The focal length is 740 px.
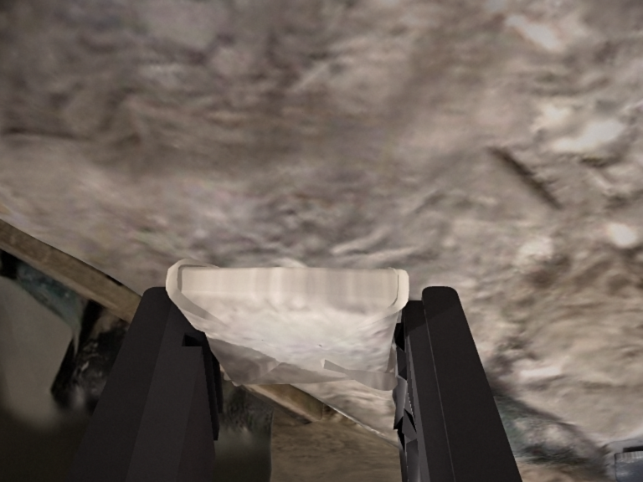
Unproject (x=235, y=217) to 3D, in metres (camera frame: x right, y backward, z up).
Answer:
(-0.026, -0.224, 0.007)

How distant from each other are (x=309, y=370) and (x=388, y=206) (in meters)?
0.147

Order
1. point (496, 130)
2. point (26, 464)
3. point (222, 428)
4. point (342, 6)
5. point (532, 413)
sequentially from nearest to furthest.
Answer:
point (342, 6)
point (496, 130)
point (532, 413)
point (26, 464)
point (222, 428)

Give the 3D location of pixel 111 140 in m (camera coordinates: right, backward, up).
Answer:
(-0.058, -0.204, 0.028)

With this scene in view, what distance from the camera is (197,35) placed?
0.575ft

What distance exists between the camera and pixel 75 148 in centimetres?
20.8

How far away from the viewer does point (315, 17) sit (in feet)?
0.562

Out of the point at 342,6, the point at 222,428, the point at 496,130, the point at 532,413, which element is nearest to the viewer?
the point at 342,6

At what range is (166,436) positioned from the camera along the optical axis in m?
0.062

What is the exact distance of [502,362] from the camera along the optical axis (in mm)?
273

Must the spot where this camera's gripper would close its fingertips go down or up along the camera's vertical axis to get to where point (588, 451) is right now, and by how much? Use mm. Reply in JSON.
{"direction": "down", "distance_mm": 80}

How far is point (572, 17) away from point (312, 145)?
0.074m

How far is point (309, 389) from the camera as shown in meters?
0.303

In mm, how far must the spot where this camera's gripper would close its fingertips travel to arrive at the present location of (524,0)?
114

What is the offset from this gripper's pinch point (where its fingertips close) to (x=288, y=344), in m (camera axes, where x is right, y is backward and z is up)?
(-0.001, 0.011, 0.002)

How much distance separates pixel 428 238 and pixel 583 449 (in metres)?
0.155

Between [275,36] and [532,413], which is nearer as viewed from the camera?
[275,36]

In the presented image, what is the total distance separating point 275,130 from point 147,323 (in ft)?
0.429

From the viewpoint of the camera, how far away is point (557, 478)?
34.9 centimetres

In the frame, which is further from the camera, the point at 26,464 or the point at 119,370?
the point at 26,464

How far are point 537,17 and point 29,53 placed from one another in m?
0.123

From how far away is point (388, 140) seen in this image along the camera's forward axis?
0.197 metres

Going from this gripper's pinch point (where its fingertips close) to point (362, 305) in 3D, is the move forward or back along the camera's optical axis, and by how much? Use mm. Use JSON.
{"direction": "back", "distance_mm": 16}

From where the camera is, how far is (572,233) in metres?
0.223

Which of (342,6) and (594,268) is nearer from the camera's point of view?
(342,6)

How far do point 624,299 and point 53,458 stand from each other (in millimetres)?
1151

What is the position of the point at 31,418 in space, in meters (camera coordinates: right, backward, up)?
(-0.472, -1.199, -0.290)
